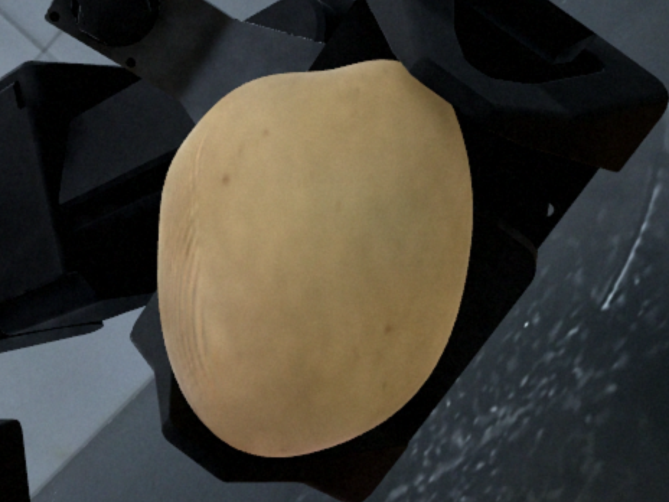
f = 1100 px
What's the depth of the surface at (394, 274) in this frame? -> 16.2 cm
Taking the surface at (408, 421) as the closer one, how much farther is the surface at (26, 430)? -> 95.0 cm
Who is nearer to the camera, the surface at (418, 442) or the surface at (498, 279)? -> the surface at (498, 279)
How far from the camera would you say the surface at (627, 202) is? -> 55.0 cm
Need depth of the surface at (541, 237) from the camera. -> 26.3 cm
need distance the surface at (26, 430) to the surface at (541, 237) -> 103.6 cm
